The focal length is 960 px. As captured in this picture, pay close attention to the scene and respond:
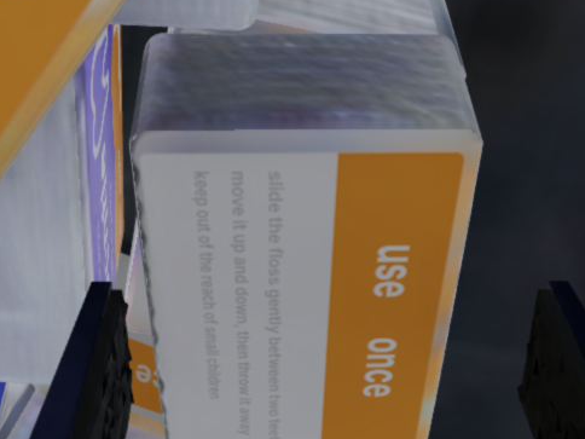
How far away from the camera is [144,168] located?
156mm

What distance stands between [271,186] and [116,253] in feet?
0.28

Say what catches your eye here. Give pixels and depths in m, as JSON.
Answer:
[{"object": "box", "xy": [272, 134], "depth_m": 0.154}]

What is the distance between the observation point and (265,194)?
160 mm

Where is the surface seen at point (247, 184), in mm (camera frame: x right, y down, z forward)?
(-7, -6, 159)

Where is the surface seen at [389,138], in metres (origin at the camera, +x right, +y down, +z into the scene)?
(0.015, -0.013, 0.154)

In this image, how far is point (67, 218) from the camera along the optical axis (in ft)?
0.58

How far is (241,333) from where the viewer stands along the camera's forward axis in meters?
0.18

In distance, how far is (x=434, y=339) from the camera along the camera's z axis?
0.600 ft

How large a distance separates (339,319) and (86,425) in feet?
0.19

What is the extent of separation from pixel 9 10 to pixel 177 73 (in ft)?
0.18

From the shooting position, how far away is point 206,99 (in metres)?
0.16

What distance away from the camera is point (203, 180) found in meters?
0.16

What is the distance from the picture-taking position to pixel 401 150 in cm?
15.5

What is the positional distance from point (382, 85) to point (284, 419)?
0.07m
